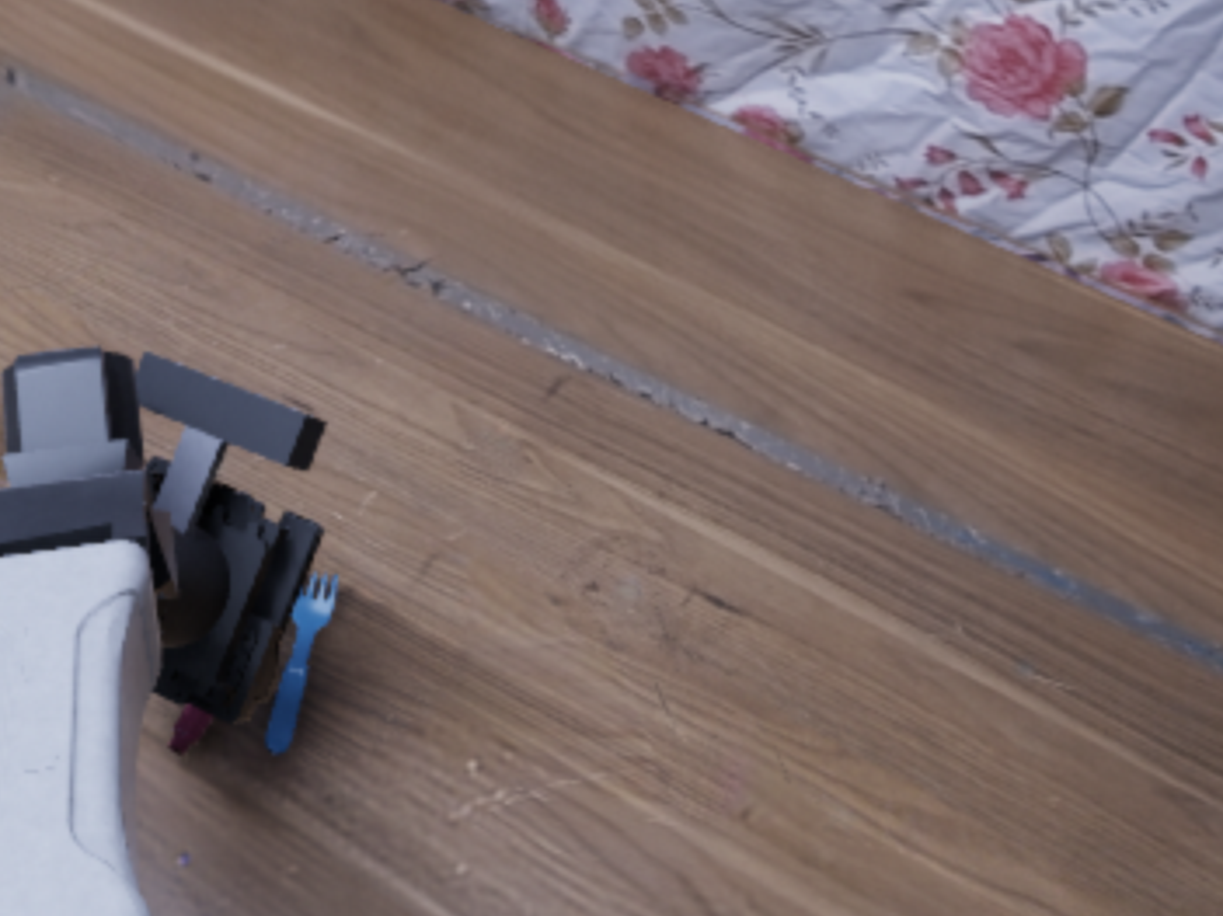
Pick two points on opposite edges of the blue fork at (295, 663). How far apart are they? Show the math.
True span: about 10.4 cm
Endpoints: (268, 750), (322, 578)
Apparent span = sqrt((322 - 268)^2 + (750 - 578)^2) = 180 px
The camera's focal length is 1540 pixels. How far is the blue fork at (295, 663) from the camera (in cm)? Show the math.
Distance from the camera = focal length * true span / apparent span = 1540 * 10.4 / 180 = 89.0 cm
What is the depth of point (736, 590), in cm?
91.7
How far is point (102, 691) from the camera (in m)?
0.480
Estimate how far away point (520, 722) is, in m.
0.854
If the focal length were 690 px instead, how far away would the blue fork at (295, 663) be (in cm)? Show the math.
Distance from the camera = focal length * true span / apparent span = 690 * 10.4 / 180 = 39.9 cm
